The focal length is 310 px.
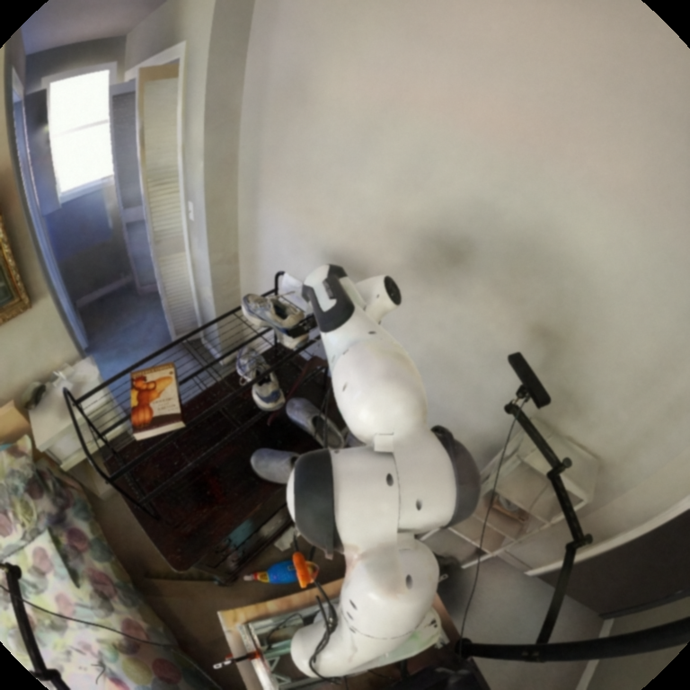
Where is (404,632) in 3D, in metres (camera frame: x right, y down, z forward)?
(0.066, 0.317, 0.238)

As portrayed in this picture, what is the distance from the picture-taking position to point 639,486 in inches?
28.87

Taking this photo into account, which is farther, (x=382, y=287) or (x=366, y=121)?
(x=366, y=121)

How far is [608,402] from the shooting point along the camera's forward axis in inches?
29.76

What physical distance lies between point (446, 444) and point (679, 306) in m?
0.84

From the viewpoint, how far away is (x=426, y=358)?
1217mm

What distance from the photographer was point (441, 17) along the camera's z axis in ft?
1.71

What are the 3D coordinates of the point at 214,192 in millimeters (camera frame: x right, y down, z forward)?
(-678, -790, 1397)

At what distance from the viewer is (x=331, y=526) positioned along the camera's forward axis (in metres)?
0.26

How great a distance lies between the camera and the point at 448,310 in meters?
1.05

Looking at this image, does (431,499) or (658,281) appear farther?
(658,281)

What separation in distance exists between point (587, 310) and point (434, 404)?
0.76m

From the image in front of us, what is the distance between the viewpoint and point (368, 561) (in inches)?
10.04

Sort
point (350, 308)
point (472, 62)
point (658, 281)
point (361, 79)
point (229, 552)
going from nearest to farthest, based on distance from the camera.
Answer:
point (350, 308) → point (658, 281) → point (472, 62) → point (361, 79) → point (229, 552)

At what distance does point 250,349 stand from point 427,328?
64.8cm

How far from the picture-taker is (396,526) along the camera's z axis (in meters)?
0.27

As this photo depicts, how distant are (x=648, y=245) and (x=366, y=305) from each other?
77.1 centimetres
